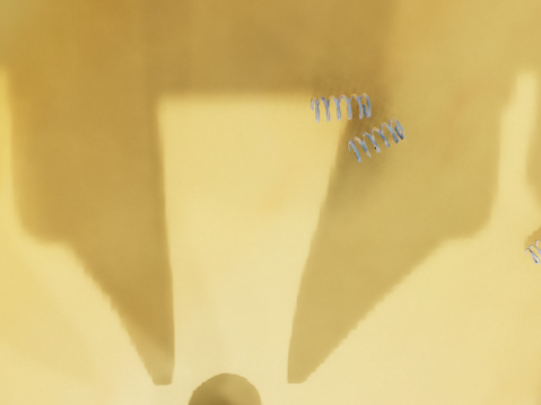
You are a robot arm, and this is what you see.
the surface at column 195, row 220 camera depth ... 4.1 in
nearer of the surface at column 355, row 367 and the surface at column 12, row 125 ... the surface at column 12, row 125
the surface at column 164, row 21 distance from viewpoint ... 3.7 in
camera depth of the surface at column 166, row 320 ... 4.3 in
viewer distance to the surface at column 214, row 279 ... 4.3 in
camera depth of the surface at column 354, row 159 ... 4.1 in
